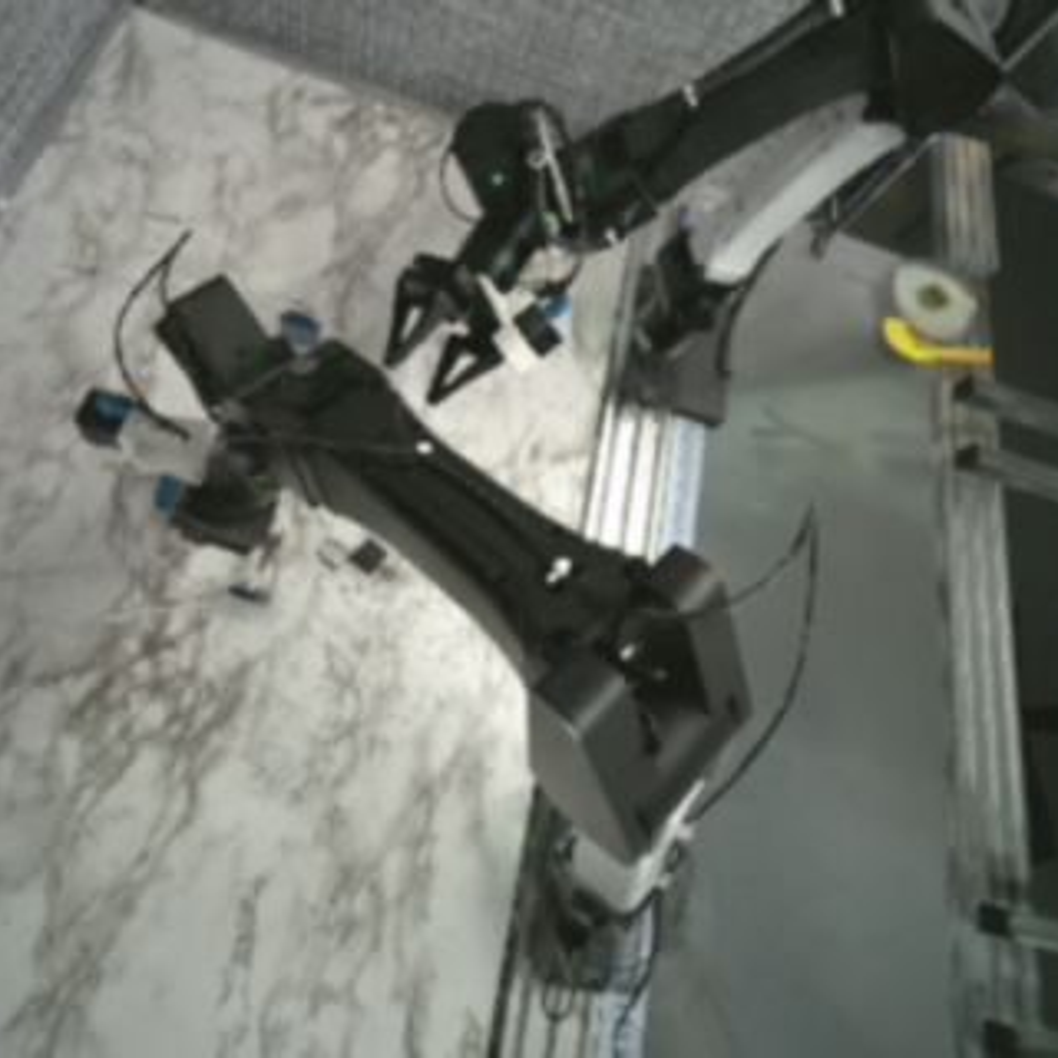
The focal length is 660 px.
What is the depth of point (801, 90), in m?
0.477
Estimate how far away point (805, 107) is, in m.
0.492
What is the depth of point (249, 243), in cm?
76.9
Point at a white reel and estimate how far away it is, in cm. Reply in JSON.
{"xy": [947, 322], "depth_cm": 93.7}
